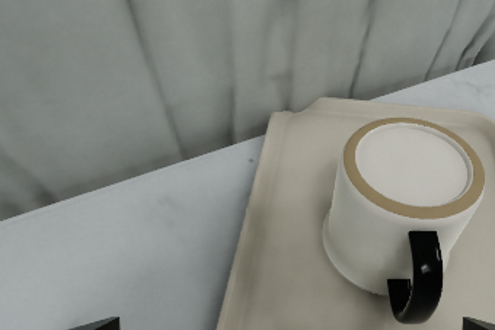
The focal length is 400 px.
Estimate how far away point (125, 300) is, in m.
0.233
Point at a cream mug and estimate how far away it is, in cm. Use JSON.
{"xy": [408, 176], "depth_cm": 19.5}
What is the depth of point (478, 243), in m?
0.255
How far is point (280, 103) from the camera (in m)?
0.319
